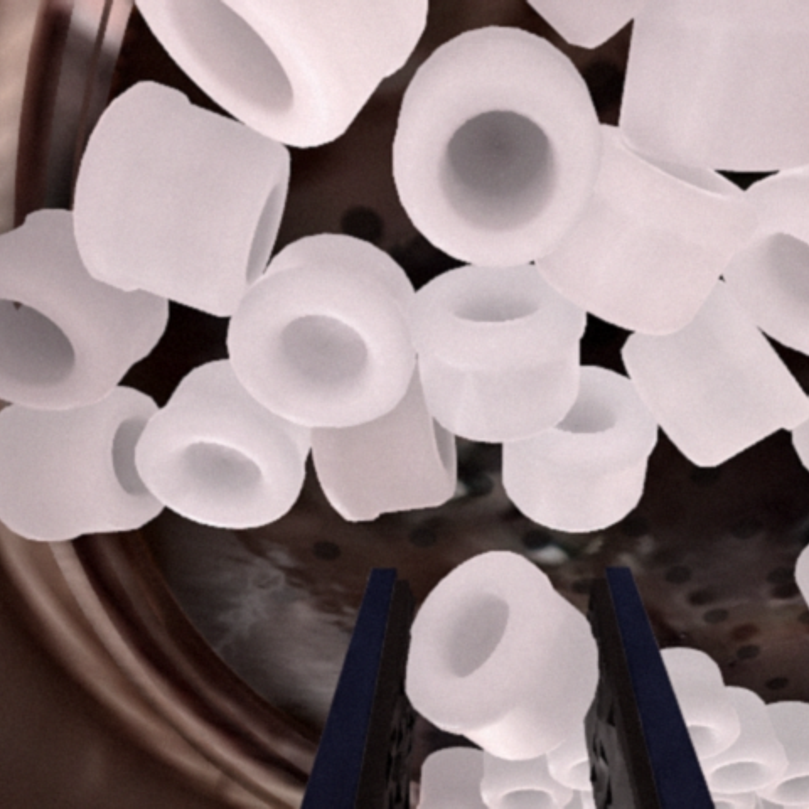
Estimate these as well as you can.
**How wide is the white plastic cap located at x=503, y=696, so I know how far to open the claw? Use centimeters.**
about 2.6 cm

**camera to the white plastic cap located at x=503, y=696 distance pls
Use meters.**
about 0.073 m

